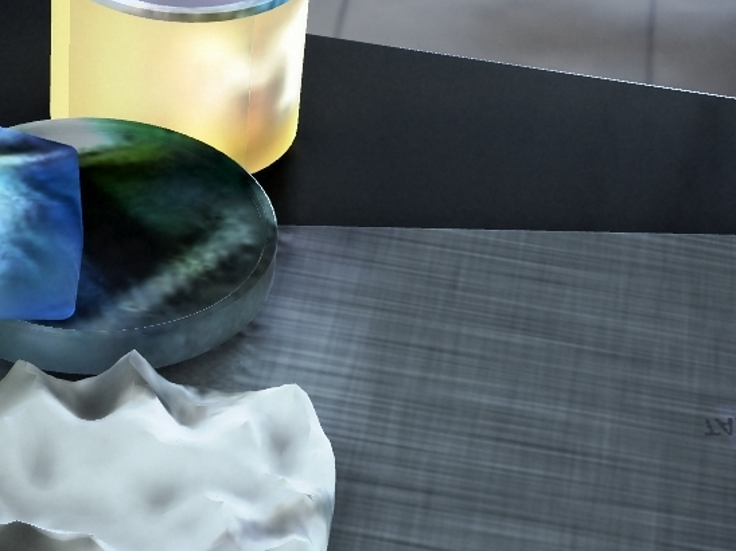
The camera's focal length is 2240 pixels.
Operator: Find the depth of pixel (698, 235). I need it in mm. Number only.
Robot: 677
Operator: Pixel (337, 23) or pixel (571, 289), which one's closer?
Robot: pixel (571, 289)
Operator: Which of pixel (454, 174) and pixel (154, 516) is at the greater distance from the camera?
Robot: pixel (454, 174)
Operator: Camera distance of pixel (256, 360)? I need it in mm. Number only.
Robot: 611
Operator: Estimate the distance between the camera and pixel (478, 337). I need it in mm. Number only.
Robot: 628
Operator: Could you work out the distance between pixel (256, 360) and pixel (154, 516)? I need it in mm. Number only.
Robot: 87
